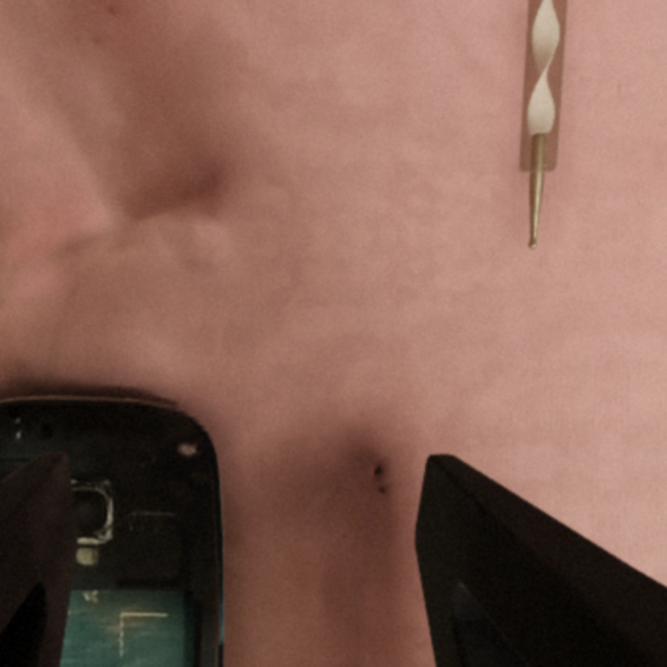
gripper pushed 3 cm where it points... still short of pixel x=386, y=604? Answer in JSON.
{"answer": true}
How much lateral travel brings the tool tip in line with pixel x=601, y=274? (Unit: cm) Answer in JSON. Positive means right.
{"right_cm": 8.2}
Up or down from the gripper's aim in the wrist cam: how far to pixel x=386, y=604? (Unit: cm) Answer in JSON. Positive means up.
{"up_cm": -7.8}
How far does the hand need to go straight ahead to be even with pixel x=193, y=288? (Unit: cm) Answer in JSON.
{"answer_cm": 7.9}
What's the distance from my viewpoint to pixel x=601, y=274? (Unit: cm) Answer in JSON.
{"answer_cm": 15.9}
